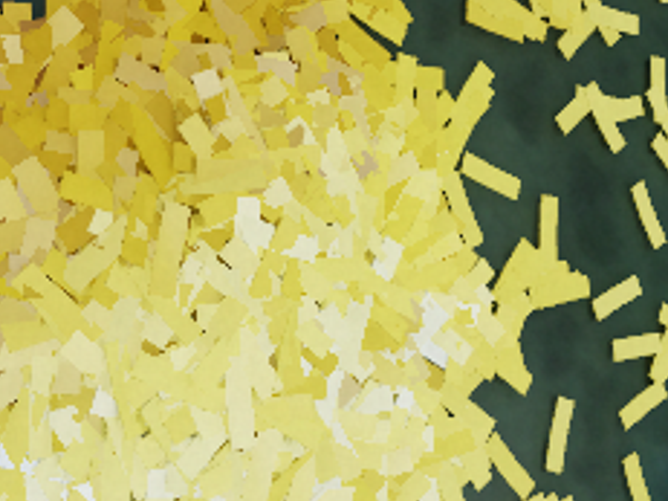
Which is more close to camera, the spot at pixel x=550, y=91 or the spot at pixel x=336, y=276?
(A) the spot at pixel x=336, y=276
(B) the spot at pixel x=550, y=91
A

Which has the lower depth value, the spot at pixel x=250, y=247 or the spot at pixel x=461, y=279?
(A) the spot at pixel x=250, y=247
(B) the spot at pixel x=461, y=279
A

How much is the distance from the spot at pixel x=550, y=91 to the spot at pixel x=504, y=209?
(A) 5.2 cm
(B) 2.8 cm
(C) 0.8 cm
(D) 1.5 cm
B

Length of the straight line joining the spot at pixel x=348, y=215 and the spot at pixel x=250, y=247?
(A) 4.2 cm
(B) 2.0 cm
B

Need to know the nearer one: the spot at pixel x=192, y=386 or the spot at pixel x=504, y=209.
(A) the spot at pixel x=504, y=209
(B) the spot at pixel x=192, y=386
B

Depth reading at the spot at pixel x=348, y=215?
(A) 10.0 cm
(B) 2.8 cm
(C) 5.3 cm
(D) 18.7 cm
D

